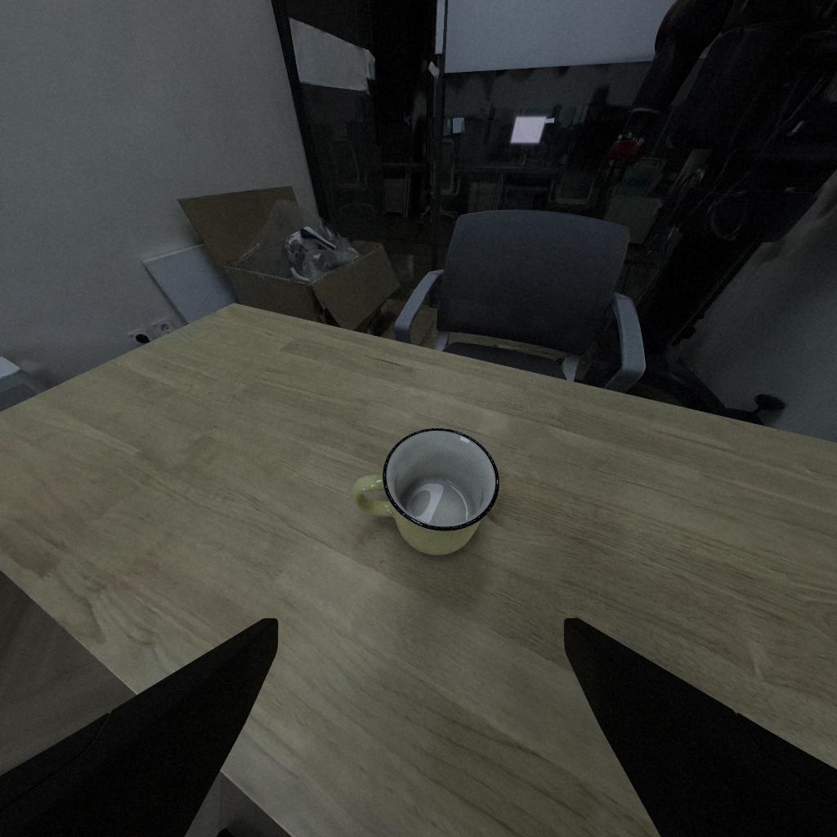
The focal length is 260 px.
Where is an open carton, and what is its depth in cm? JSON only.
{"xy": [343, 284], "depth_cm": 137.7}
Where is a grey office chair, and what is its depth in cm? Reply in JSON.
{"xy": [484, 283], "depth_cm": 79.8}
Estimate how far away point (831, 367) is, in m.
0.875
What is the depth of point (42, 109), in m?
0.860
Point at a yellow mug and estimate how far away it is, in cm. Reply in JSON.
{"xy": [421, 495], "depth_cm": 28.2}
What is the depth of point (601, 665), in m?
0.063
